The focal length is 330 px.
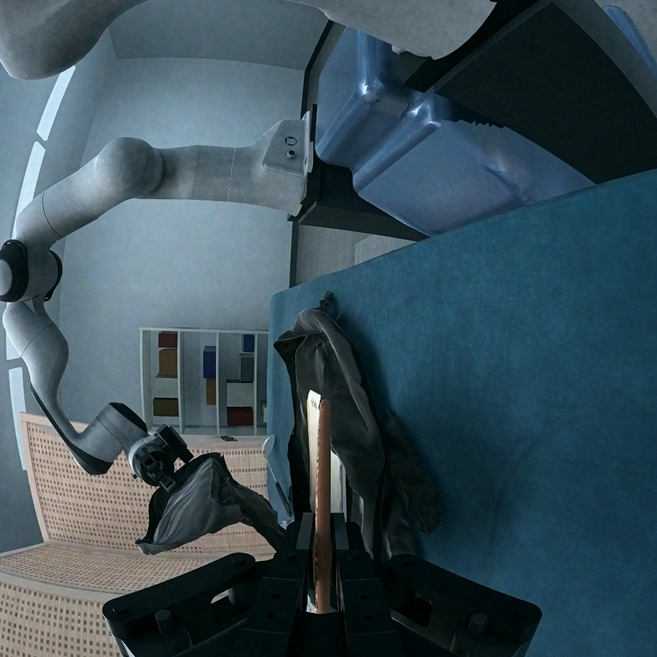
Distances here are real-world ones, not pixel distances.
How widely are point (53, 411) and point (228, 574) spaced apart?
2.258 ft

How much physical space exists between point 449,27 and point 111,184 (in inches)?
20.30

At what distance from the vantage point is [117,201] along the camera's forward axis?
0.48 meters

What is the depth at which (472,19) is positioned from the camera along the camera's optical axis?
137 millimetres

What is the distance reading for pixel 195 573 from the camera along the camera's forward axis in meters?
0.09

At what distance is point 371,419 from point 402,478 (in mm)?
60

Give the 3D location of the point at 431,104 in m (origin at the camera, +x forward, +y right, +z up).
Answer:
(0.311, 0.119, 0.258)

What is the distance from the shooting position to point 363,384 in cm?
30.2

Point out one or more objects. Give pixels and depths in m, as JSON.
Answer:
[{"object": "round brown woven placemat", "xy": [321, 526], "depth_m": 0.124}]

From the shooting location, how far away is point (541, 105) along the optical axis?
20.8cm

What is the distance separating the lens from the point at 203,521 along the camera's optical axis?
283mm

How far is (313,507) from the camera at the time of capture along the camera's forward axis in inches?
18.76

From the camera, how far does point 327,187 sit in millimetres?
576

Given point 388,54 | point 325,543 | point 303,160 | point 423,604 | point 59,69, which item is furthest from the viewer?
point 303,160

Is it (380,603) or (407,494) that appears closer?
(380,603)

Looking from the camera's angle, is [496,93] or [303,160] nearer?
[496,93]

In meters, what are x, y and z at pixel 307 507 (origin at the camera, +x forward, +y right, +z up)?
(0.546, -0.039, -0.325)

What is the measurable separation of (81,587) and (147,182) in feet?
3.07
